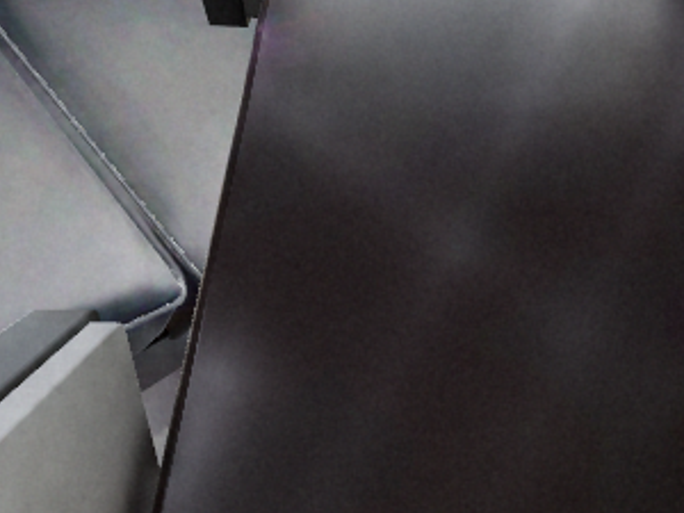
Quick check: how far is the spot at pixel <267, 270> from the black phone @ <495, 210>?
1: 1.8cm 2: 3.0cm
2
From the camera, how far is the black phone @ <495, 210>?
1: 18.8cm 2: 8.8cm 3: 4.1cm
2
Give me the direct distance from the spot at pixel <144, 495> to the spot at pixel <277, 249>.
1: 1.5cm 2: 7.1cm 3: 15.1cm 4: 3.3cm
4
